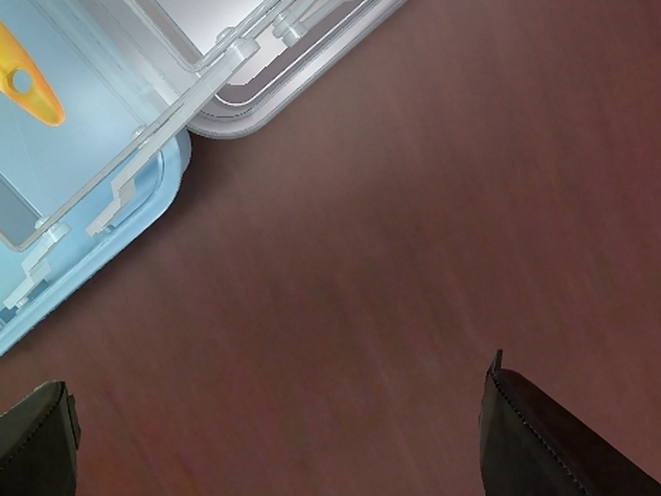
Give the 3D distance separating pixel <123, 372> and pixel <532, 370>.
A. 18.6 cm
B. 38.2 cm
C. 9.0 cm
A
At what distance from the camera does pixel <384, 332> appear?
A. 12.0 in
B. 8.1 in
A
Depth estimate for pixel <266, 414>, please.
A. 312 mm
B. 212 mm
A
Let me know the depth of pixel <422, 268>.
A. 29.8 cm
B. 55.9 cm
A
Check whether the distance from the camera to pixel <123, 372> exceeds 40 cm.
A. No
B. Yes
A
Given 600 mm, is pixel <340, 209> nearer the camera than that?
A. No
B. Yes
B
